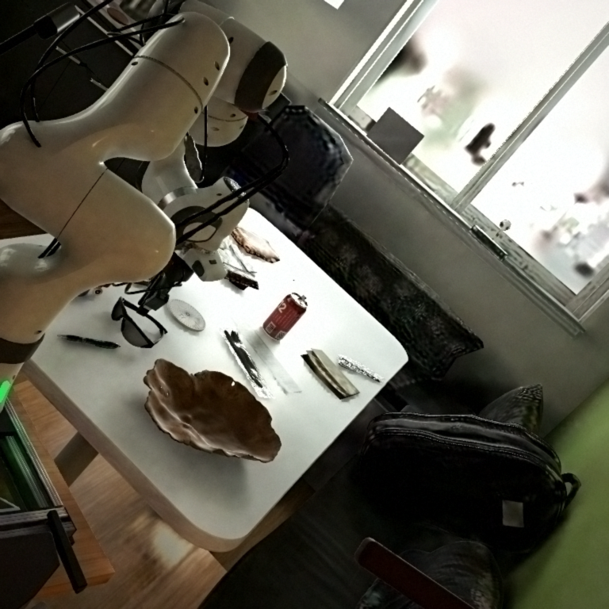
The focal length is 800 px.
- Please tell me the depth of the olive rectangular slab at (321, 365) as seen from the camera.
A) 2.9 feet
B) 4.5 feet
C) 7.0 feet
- C
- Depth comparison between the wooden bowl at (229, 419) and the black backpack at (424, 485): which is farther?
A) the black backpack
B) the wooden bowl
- A
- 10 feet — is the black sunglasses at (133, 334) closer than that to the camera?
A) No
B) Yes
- B
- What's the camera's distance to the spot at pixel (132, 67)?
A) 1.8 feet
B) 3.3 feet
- B
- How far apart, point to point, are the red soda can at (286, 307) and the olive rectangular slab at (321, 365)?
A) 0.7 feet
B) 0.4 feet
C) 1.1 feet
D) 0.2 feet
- A
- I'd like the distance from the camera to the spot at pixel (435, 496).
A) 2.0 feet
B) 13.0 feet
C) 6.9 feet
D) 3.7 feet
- C
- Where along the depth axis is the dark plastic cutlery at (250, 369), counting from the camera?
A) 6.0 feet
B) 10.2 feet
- A
